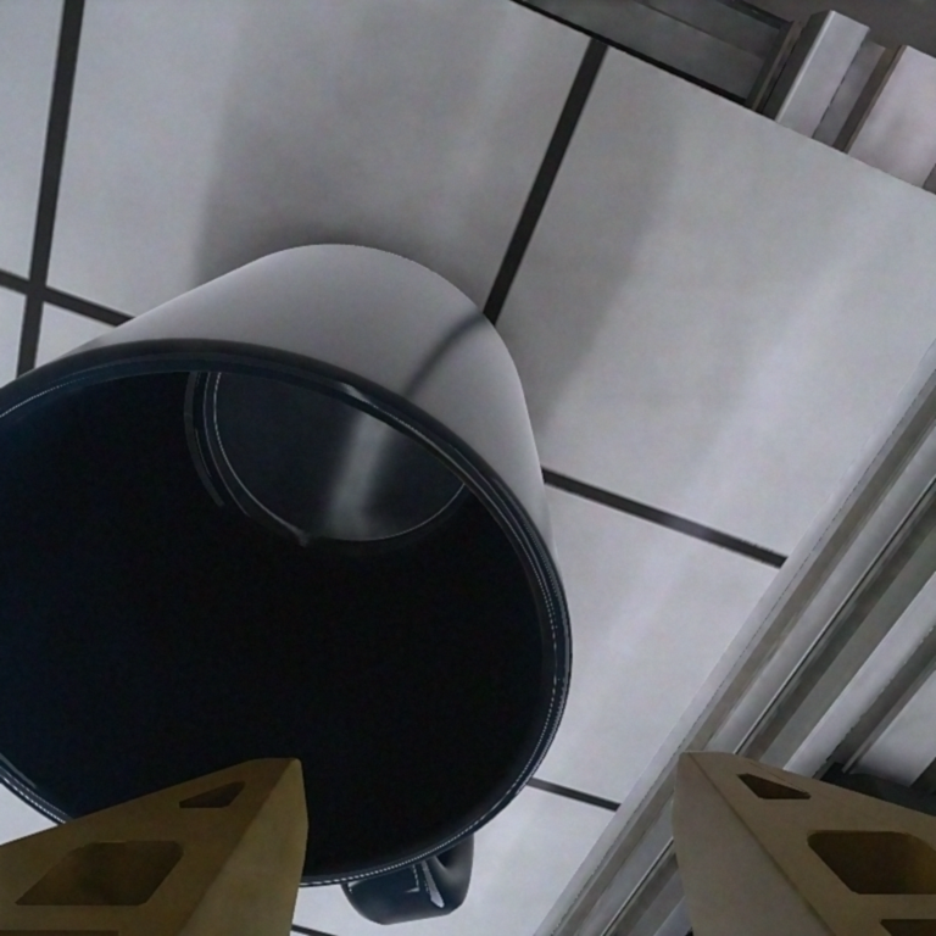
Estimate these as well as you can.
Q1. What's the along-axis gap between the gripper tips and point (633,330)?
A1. 10 cm in the pointing direction.

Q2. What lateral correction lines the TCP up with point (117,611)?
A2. From here, 7 cm to the left.

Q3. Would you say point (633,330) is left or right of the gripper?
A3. The answer is right.

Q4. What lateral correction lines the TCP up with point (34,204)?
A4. Around 10 cm to the left.

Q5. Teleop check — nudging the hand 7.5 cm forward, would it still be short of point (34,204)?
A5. Yes.

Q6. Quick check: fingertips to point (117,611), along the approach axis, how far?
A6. Approximately 5 cm.

